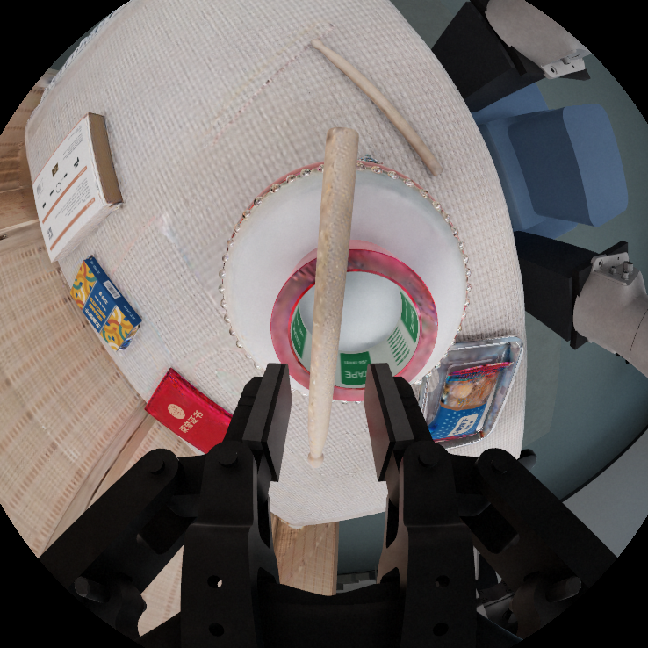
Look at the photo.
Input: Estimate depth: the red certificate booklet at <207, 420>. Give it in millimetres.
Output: 425 mm
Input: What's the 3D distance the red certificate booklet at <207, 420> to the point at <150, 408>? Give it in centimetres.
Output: 13.8 cm
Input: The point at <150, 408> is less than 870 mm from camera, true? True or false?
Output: true
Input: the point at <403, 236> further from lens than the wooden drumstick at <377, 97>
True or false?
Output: false
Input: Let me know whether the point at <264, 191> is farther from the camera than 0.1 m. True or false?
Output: true
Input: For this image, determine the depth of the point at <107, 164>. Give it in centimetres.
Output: 23.4 cm
